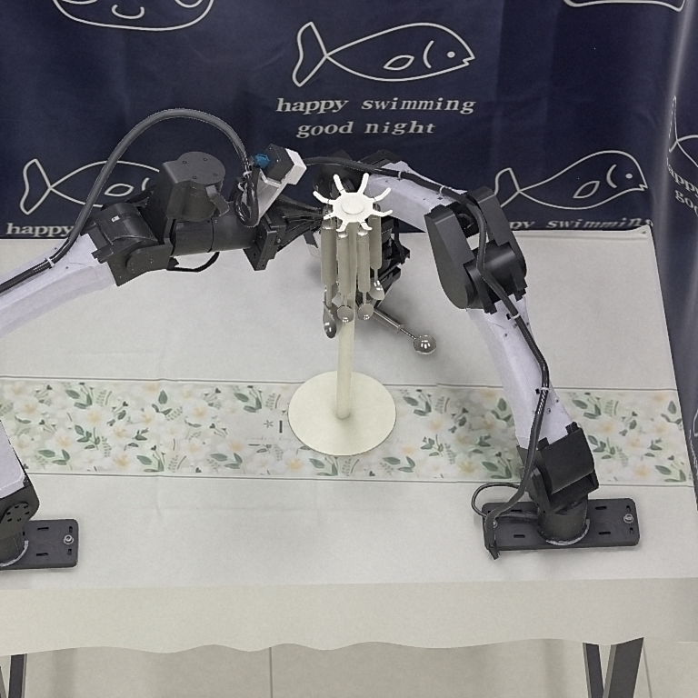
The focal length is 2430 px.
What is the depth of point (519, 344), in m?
3.005
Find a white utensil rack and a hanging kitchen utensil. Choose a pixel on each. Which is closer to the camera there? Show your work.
White utensil rack: at (353, 425), depth ≈ 324.7 cm
Hanging kitchen utensil: at (361, 234), depth ≈ 293.4 cm
Comparison: 293.4 < 324.7
Answer: hanging kitchen utensil
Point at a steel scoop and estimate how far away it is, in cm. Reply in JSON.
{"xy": [331, 313], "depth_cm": 306.1}
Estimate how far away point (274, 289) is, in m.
3.406
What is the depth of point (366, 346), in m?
3.340
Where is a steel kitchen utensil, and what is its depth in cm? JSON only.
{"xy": [421, 346], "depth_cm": 333.7}
